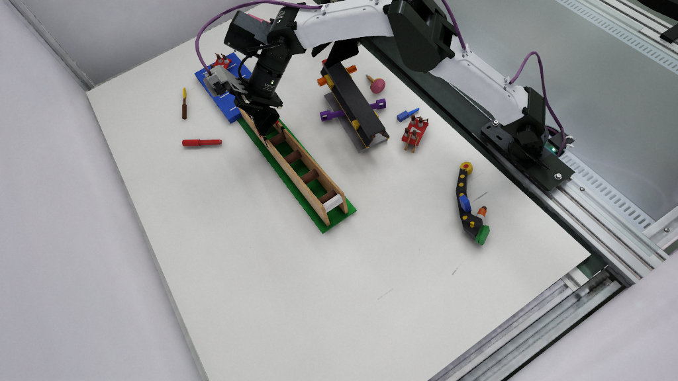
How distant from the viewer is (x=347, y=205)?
0.88m

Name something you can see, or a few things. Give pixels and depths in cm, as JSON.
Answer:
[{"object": "crew", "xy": [414, 127], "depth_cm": 94.4}, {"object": "long channel", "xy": [348, 112], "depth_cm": 93.8}, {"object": "long black beam", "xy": [346, 83], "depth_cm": 94.6}, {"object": "stern", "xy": [477, 228], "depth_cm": 79.2}]

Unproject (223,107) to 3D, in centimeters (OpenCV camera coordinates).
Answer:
(-29.4, -21.1, 105.3)

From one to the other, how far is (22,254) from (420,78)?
2.895 feet

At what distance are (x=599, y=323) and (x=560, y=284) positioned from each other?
0.25 metres

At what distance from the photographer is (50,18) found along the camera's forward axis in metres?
1.05

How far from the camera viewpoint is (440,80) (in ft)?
3.40

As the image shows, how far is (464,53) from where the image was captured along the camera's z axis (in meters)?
0.70

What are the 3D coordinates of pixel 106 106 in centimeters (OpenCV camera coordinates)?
(-63.3, -22.9, 113.0)

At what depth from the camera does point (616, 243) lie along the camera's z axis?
779 millimetres

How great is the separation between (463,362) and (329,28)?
24.66 inches

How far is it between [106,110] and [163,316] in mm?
651

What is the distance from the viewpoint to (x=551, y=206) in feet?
2.73

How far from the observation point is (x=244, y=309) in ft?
2.63

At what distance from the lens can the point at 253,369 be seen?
74.3cm

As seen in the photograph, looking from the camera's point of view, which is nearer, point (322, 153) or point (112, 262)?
point (112, 262)

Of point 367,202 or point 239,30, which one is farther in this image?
point 367,202

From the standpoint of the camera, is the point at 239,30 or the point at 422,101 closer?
the point at 239,30
